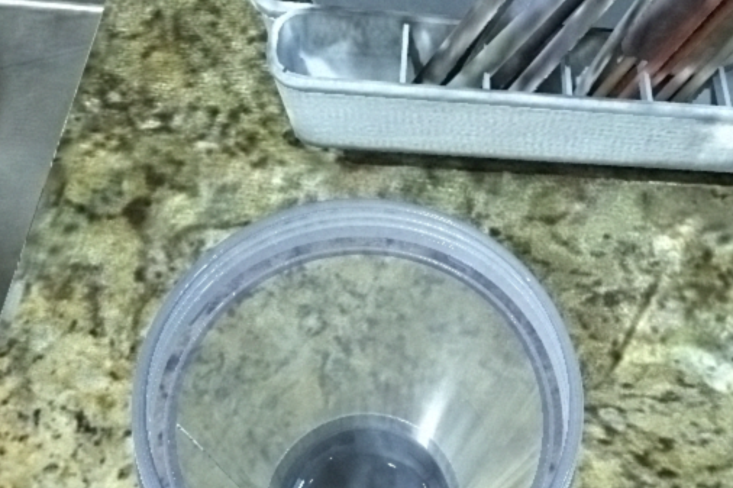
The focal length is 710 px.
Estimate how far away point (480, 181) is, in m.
0.381
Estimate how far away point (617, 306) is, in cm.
35.6
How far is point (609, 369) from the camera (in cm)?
33.9
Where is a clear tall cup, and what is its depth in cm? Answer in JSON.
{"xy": [339, 482], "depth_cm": 29.6}
